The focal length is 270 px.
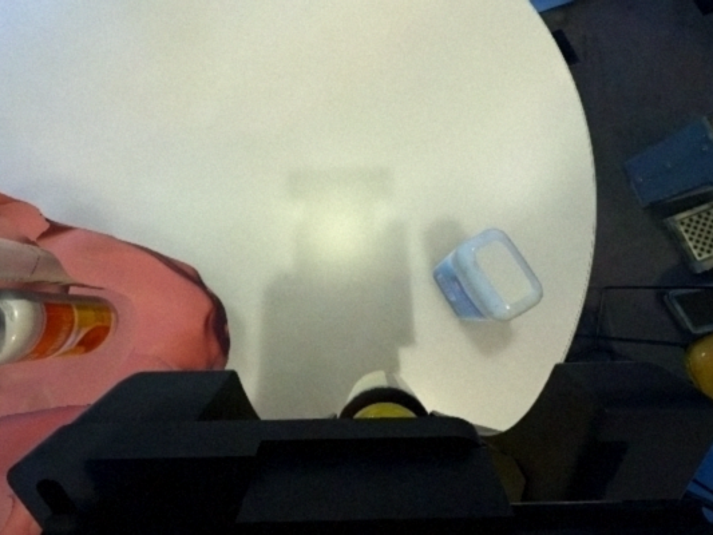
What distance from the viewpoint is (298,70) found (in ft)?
1.08

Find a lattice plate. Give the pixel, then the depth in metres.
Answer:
(709, 241), 1.169 metres

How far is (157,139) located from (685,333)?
2019mm

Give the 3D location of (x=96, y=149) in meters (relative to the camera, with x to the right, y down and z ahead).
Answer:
(-0.287, -0.133, 0.329)

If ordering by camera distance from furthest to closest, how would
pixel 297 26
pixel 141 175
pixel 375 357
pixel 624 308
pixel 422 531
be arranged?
1. pixel 624 308
2. pixel 297 26
3. pixel 141 175
4. pixel 375 357
5. pixel 422 531

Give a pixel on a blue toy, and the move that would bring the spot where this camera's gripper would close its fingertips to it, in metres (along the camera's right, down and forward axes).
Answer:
(677, 170), offset (1.408, -0.509, 0.946)

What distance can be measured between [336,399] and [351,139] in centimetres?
27.1

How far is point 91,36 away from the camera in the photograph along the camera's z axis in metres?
0.36

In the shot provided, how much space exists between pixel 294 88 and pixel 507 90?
0.809ft

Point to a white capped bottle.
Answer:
(60, 333)

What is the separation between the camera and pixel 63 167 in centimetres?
32.8

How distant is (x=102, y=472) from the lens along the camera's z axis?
36 mm

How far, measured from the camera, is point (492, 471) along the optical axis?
0.102ft

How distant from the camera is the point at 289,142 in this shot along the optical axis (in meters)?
0.31

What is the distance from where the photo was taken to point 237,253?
29.2 centimetres

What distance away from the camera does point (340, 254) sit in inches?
11.11

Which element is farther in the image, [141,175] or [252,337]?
[141,175]

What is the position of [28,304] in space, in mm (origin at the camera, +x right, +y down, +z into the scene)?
(-236, 27, 218)

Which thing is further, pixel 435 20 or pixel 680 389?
pixel 435 20

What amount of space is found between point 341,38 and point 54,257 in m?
0.36
